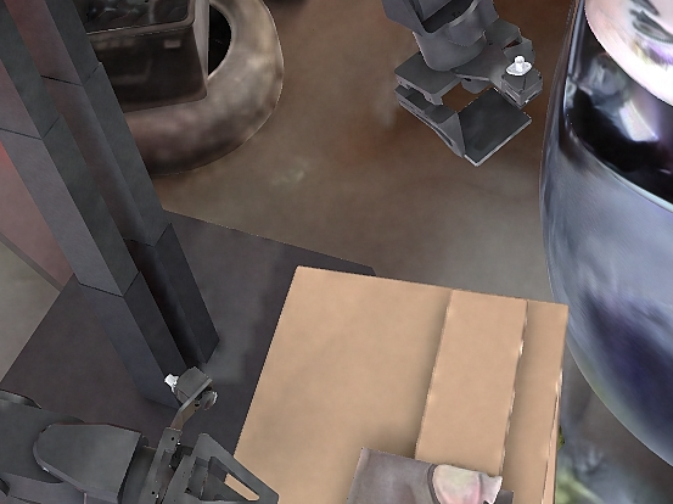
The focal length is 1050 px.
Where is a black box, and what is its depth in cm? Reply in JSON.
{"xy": [155, 59], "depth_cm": 222.2}
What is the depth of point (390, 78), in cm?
258.2
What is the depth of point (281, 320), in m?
1.127
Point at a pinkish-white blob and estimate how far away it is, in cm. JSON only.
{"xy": [477, 487], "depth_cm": 94.2}
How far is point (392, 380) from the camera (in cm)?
106.5
